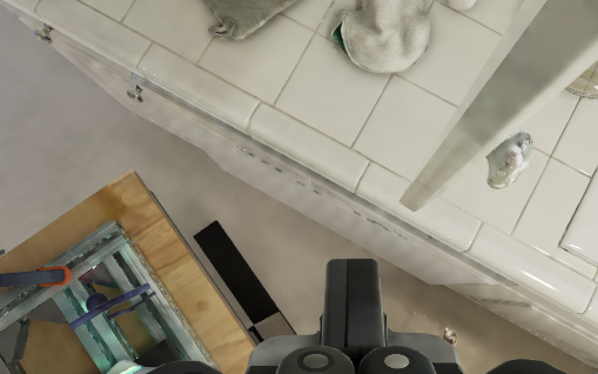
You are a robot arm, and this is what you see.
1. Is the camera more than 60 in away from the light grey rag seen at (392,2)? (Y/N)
N
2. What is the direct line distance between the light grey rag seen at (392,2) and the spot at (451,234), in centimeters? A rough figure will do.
Just about 29 cm.
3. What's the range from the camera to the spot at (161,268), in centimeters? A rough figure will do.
About 90 cm from the camera.
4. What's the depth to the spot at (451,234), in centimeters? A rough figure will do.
Close to 82 cm.
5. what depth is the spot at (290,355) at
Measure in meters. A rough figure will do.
Maybe 0.11 m.
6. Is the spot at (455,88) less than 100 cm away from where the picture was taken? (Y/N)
Y
